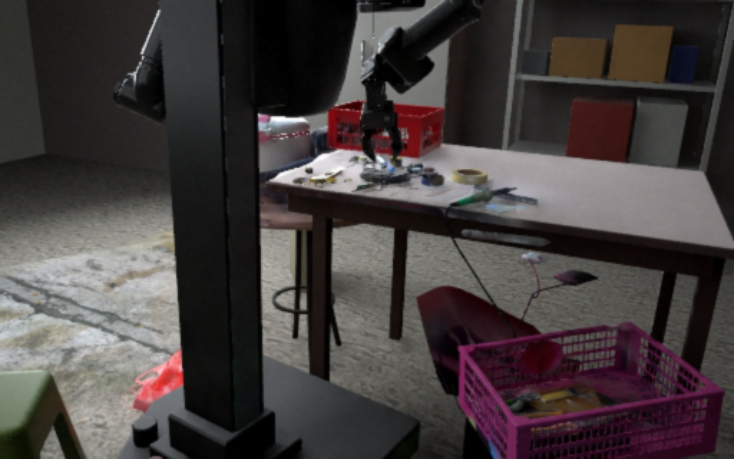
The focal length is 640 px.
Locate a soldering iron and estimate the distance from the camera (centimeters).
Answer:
(488,197), 152.6 centimeters

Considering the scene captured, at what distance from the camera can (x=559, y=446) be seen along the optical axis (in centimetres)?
108.2

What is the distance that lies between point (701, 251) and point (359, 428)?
840 millimetres

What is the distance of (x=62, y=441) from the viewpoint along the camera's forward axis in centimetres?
151.4

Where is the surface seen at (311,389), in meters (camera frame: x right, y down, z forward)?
(-0.142, 0.412, 1.637)

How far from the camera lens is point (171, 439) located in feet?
4.42

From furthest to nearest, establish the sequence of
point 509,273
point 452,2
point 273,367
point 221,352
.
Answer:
point 509,273, point 273,367, point 452,2, point 221,352

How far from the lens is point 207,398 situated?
1.30m

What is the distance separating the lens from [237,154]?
44.27 inches

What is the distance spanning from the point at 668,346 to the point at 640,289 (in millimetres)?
592

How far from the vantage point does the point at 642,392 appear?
1334 millimetres

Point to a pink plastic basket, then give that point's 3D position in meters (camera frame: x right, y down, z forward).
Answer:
(674, 426), at (0.549, 0.352, 1.134)

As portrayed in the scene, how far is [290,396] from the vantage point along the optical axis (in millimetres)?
1603

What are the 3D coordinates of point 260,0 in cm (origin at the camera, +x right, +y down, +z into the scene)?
(-18.1, -38.7, 107.4)

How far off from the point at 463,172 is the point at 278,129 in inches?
24.92

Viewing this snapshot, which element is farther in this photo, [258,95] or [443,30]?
[443,30]

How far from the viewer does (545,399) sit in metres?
1.25

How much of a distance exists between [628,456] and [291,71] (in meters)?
0.92

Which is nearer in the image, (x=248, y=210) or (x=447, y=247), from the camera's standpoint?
(x=248, y=210)
